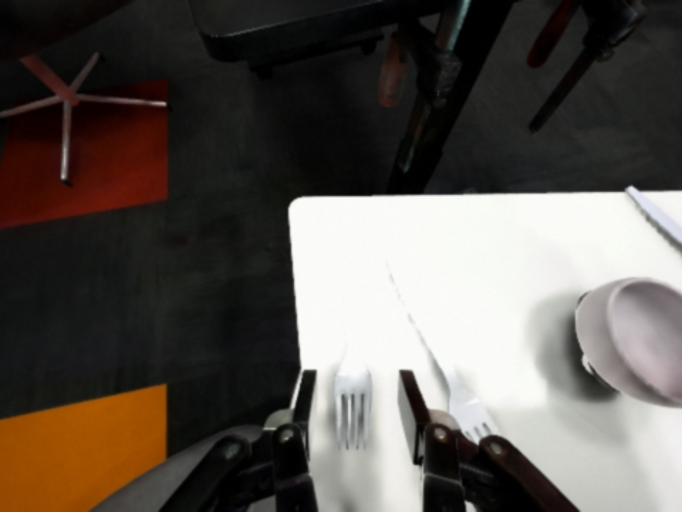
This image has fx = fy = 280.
Tell me the sideways distance I'd have to cover to line up with the spot at pixel (333, 289). (in cm)
Answer: 1.5 centimeters to the left.
Tell me the sideways distance I'd have to cover to line up with the white fork at pixel (353, 374). (in cm)
Answer: 0.1 centimeters to the left.
Tell me the sideways distance I'd have to cover to line up with the tableware at pixel (677, 333). (in cm)
Answer: 21.2 centimeters to the right.
Tell me the sideways distance I'd have to cover to line up with the spot at pixel (291, 232). (in cm)
Answer: 5.0 centimeters to the left.
Tell me the sideways distance I'd have to cover to line up with the spot at pixel (630, 414). (in cm)
Answer: 18.7 centimeters to the right.
How far off is the tableware at pixel (677, 333) from whoever took this picture, in cm?
Answer: 18.4 centimeters.
Need depth of the white fork at pixel (353, 374) from the camera. (in cm)
Answer: 18.1 centimeters.
